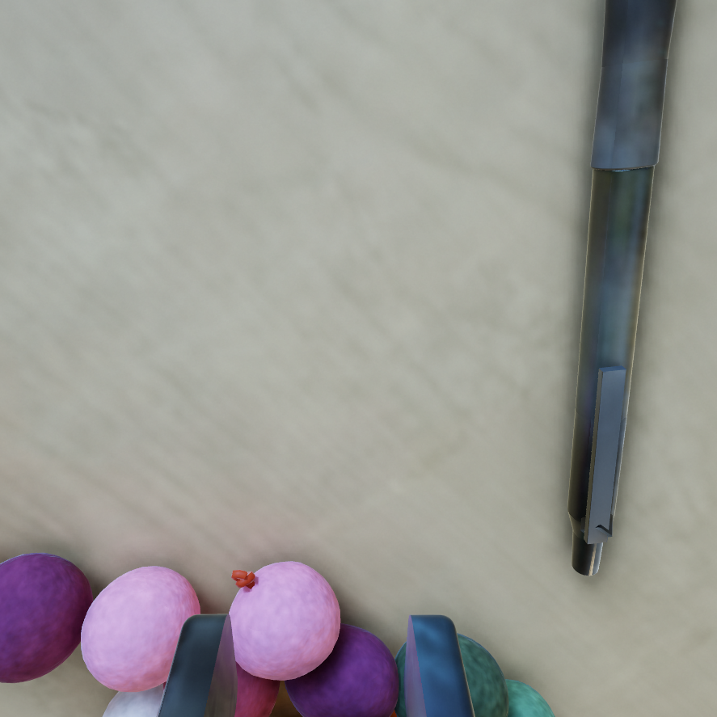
Would a 40mm advance of the TCP along its approach vector fall short of the pen?
=> no
how do i move the hand so it points straight at the pen, left/right and up/down
Answer in millimetres. Leave out the unit. Count left and up as positive.
=> [-49, +80]
Work out how far the spot at [27, 381] is from the camera's viewpoint. Answer in millimetres. Leave out the unit.
=> 116
